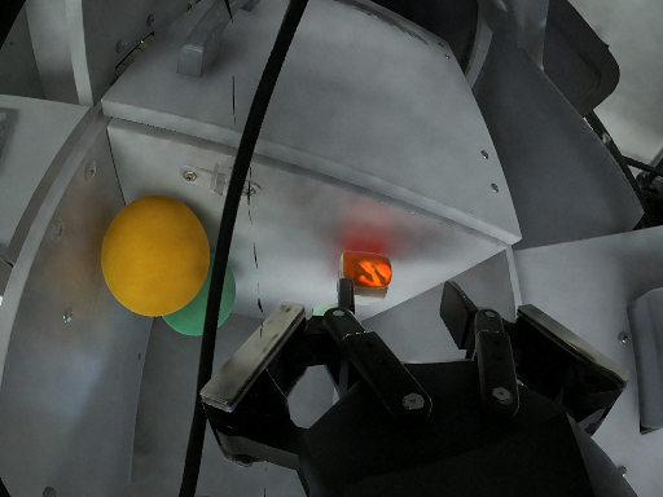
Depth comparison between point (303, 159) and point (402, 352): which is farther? point (402, 352)
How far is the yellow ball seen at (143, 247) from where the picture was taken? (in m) 0.129
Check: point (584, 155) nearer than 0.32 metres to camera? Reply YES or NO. YES.
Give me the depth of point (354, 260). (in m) 0.178
